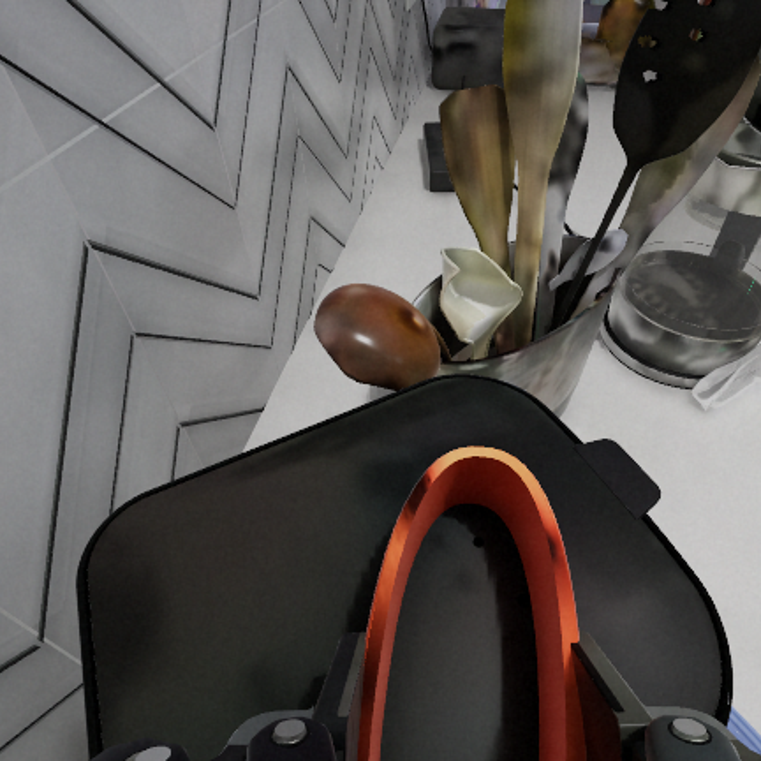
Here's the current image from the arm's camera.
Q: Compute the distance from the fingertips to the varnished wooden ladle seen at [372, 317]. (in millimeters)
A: Approximately 175 millimetres
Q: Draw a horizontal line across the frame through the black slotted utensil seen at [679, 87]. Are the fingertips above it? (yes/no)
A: No
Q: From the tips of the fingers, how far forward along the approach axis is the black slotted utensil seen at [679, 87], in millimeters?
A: Approximately 211 millimetres
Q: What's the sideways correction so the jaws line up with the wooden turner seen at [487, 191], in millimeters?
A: Right by 39 millimetres
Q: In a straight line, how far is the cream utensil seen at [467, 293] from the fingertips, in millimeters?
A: Approximately 313 millimetres
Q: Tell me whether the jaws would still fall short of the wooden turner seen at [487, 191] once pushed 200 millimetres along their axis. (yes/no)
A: Yes
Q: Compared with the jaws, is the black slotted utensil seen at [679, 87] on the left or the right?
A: Right
